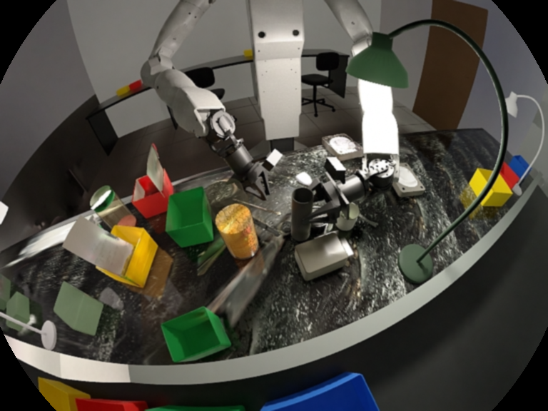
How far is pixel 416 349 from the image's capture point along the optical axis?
1.004ft

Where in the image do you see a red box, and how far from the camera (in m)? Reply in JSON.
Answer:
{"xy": [147, 193], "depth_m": 0.658}

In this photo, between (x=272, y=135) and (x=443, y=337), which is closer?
(x=443, y=337)

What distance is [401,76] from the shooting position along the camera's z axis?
0.282 meters

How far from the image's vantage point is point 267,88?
758 millimetres

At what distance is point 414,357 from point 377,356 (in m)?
0.096

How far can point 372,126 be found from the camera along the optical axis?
1.411 ft

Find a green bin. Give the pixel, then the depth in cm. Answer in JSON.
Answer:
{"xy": [201, 337], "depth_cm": 37.2}

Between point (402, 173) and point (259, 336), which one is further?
point (402, 173)

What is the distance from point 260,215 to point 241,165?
17.2 centimetres

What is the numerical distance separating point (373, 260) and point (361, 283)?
0.240 feet

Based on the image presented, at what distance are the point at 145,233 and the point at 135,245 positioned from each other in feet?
0.391

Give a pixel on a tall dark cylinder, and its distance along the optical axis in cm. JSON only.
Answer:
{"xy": [303, 193], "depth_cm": 44.6}

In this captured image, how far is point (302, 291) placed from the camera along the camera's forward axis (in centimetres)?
43.6

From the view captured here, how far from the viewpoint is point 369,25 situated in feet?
1.502

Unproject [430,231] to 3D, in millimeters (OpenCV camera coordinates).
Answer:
(474, 79, 496)

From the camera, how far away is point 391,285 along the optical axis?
417 millimetres

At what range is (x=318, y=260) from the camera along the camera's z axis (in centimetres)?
42.9

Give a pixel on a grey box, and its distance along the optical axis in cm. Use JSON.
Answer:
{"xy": [332, 254], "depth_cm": 43.6}

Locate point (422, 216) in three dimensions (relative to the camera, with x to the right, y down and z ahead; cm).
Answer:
(46.9, 3.5, 53.3)

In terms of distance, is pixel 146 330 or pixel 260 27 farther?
pixel 260 27
